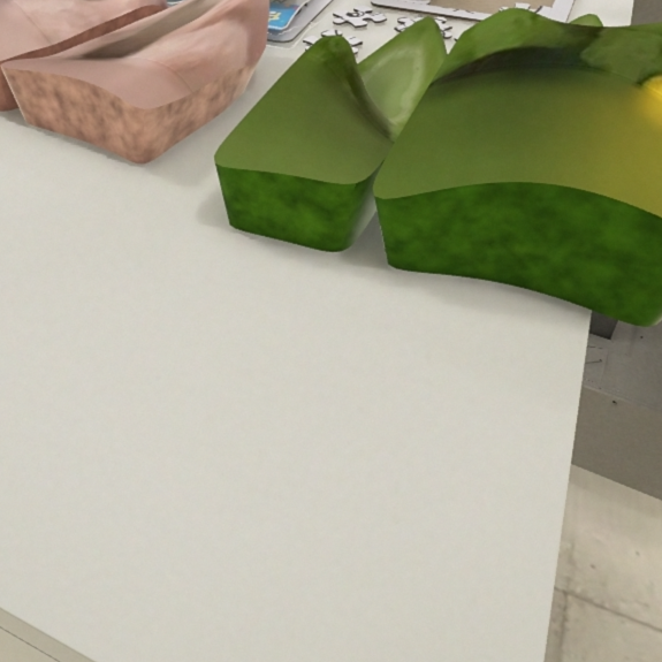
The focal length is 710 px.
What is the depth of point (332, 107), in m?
0.299
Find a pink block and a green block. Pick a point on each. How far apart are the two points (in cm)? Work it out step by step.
Pink block: at (99, 104), depth ≈ 34.0 cm
Green block: at (603, 146), depth ≈ 24.2 cm
Difference across the image ≈ 19.4 cm
Depth difference = 34.0 - 24.2 = 9.8 cm
Straight-line distance = sqrt(difference across the image^2 + depth difference^2) = sqrt(19.4^2 + 9.8^2) = 21.7 cm
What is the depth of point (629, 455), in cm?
113.5
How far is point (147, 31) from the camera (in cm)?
41.3
